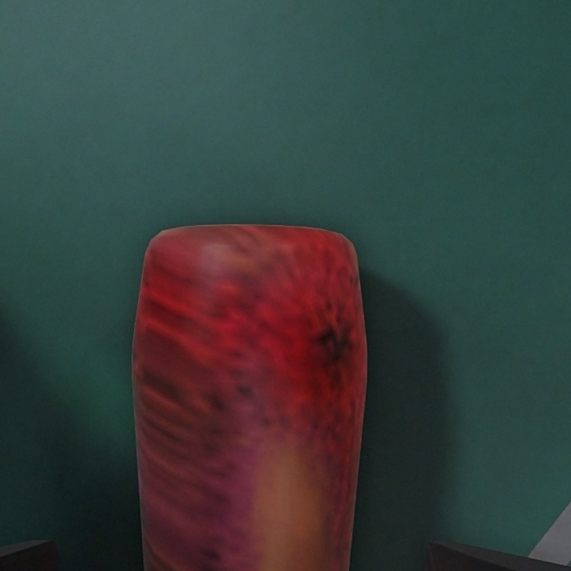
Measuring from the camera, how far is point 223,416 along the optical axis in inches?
3.16

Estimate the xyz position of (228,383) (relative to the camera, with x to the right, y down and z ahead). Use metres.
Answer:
(-0.006, 0.010, 0.080)

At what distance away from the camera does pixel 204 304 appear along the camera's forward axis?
0.267 feet

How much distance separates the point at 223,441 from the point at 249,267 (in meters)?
0.019

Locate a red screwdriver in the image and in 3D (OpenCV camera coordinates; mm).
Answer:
(226, 332), at (-6, 5, 80)

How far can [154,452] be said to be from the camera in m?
0.085

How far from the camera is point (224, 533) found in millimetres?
81

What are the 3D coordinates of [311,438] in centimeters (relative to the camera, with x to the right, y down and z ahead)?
(0.3, 1.7, 8.2)

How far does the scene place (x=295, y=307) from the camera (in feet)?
0.268

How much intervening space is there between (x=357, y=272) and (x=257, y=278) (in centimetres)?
1.5

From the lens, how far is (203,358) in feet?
0.264

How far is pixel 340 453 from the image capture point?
0.086 meters

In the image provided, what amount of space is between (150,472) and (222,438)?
0.011 m

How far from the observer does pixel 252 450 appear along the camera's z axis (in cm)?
8.0

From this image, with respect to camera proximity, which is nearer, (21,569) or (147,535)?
(21,569)
